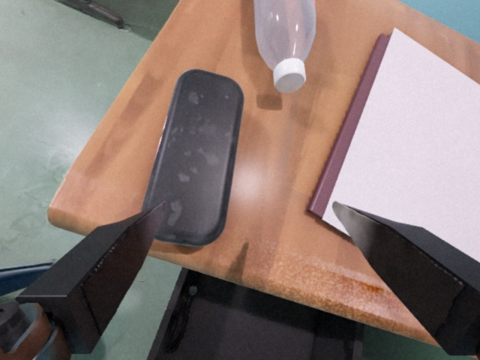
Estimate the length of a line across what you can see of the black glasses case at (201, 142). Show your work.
Actual size ≈ 14.4 cm
Endpoints: (176, 244), (219, 74)
Size in pixels = √((219 - 176)² + (244 - 74)²) = 175 px
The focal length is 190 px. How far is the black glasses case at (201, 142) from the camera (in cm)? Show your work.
Distance from the camera = focal length · actual size / size in pixels = 190 · 14.4 / 175 = 15.6 cm
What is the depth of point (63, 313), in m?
0.042
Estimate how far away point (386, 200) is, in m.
0.202
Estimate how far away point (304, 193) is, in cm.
19.5
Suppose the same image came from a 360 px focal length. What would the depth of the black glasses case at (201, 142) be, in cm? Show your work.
Distance from the camera = focal length · actual size / size in pixels = 360 · 14.4 / 175 = 29.6 cm
